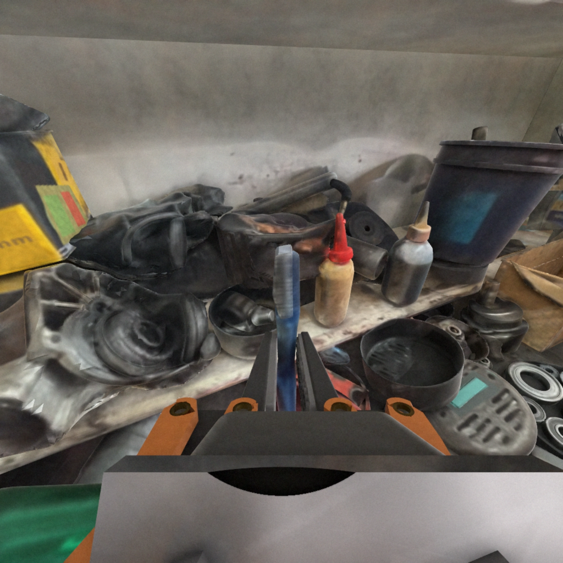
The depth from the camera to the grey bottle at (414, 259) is twenty-six centimetres.
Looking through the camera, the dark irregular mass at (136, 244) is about twenty-four centimetres away.
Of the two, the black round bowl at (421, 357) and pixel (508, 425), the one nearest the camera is pixel (508, 425).
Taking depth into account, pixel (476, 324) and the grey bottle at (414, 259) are sixteen centimetres apart.
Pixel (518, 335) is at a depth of thirty centimetres.
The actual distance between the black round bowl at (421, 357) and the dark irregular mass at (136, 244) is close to thirty-four centimetres.
